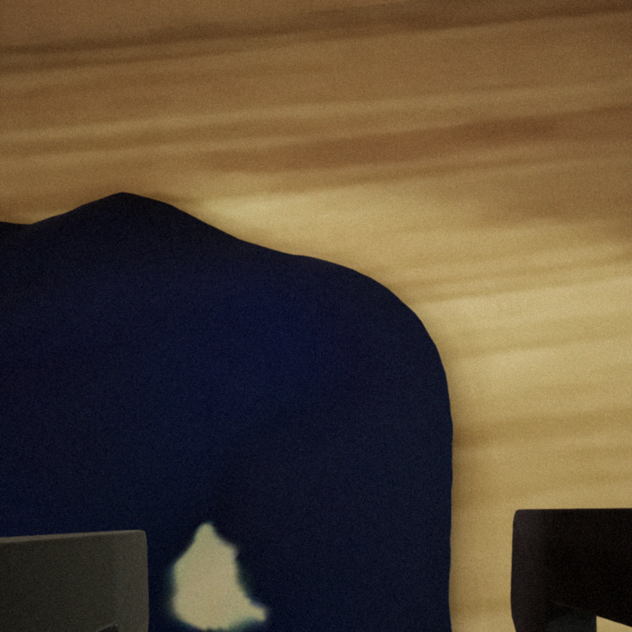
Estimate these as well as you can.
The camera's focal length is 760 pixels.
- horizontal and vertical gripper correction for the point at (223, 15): Left: 5.0cm, up: 15.3cm.
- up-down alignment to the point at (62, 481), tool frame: Down: 2.0cm.
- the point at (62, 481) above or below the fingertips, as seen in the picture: Above.
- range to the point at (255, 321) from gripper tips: 14.1cm.
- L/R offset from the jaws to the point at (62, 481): Left: 6.7cm.
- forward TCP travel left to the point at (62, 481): 9.4cm.
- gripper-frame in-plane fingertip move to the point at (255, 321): Left: 2.0cm, up: 1.6cm.
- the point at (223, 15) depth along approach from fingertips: 31.3cm.
